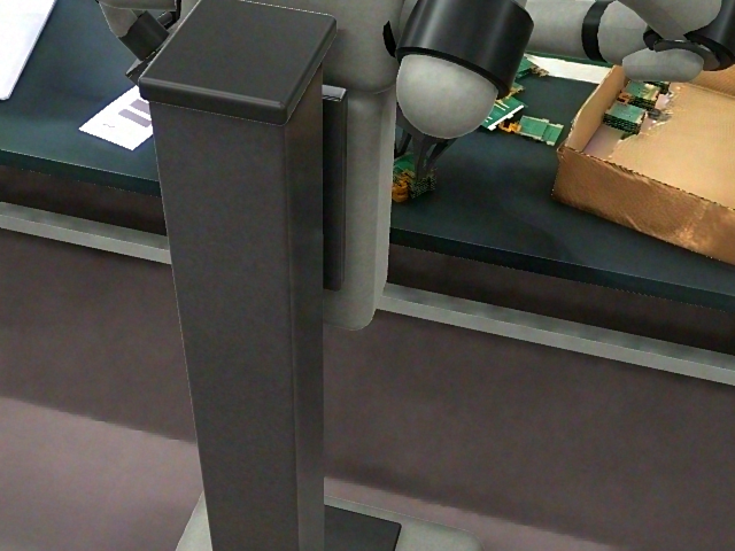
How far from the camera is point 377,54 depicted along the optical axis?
0.838m

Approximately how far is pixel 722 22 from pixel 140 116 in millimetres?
851

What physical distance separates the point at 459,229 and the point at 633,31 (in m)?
0.392

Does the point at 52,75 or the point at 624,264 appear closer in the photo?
the point at 624,264

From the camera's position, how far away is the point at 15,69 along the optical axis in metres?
1.578

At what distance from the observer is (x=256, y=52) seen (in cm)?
75.6

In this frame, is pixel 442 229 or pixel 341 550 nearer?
pixel 442 229

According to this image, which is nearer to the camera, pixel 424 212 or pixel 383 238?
pixel 383 238

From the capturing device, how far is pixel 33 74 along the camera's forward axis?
158.1 cm

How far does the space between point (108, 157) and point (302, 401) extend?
24.23 inches

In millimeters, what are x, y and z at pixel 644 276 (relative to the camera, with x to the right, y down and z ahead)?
(343, 1, 1300)

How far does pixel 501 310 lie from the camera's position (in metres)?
2.032

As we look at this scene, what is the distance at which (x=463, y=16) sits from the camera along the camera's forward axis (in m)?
0.781

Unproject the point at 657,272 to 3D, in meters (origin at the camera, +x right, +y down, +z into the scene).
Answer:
(0.360, -0.004, 1.305)

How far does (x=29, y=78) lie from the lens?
1572 millimetres

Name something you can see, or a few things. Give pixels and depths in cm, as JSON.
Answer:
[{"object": "green board", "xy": [407, 167], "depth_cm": 138.4}]

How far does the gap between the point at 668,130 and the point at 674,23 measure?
0.593 metres

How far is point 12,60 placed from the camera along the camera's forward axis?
5.225ft
